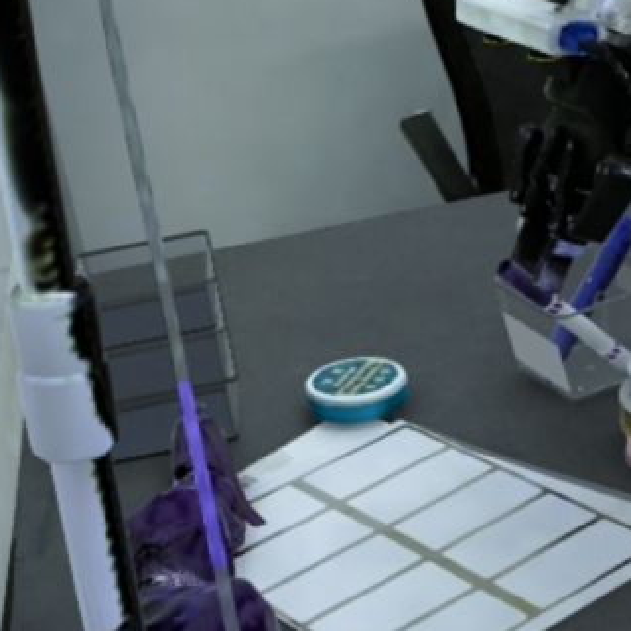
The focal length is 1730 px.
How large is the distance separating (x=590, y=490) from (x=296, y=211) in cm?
183.4

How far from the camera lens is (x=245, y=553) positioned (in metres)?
1.145

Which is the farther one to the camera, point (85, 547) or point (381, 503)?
point (381, 503)

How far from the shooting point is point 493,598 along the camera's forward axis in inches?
41.34

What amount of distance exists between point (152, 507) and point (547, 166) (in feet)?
1.222

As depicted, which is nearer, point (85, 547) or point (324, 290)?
point (85, 547)

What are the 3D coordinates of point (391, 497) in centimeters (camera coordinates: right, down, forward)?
(5.2, 12.5, 118.1)

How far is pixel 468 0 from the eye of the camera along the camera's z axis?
119.8 centimetres

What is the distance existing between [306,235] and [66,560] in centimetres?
57.8

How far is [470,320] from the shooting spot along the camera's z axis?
143.2cm

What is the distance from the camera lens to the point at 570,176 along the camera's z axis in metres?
1.202

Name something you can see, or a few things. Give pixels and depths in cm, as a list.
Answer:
- white label sheets [334, 557]: 112.2 cm

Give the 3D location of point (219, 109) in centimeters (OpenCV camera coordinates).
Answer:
(-15.8, -34.1, 286.4)

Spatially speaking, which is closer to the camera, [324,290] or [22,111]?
[22,111]

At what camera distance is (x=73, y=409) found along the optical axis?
73.5 centimetres

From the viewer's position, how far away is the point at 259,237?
9.706 ft

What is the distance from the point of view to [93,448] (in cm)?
74.4

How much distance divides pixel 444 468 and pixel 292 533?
4.81 inches
